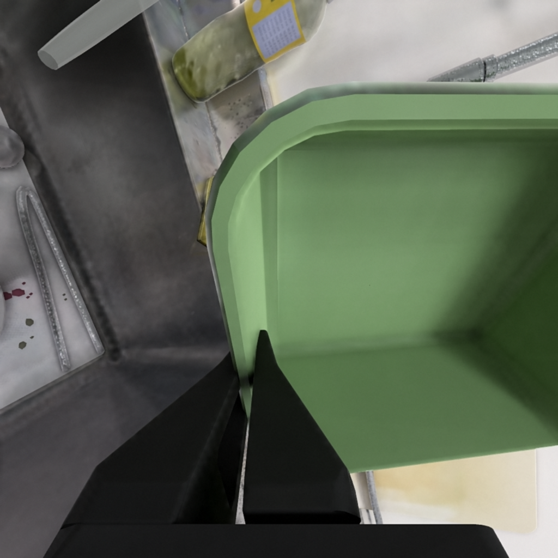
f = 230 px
How much distance separates the camera from the dish soap bottle at (x=198, y=64)? Answer in a sentence.
The distance from the camera to the dish soap bottle at (x=198, y=64) is 11.0 inches.
In end-effector terms, how much left/right and up/down until the tool tip points at the dish soap bottle at (x=198, y=64)? Answer in a sentence.
In the wrist camera view, aligning the jaws with the dish soap bottle at (x=198, y=64) takes a move of 3.4 inches to the left and 6.9 inches up.
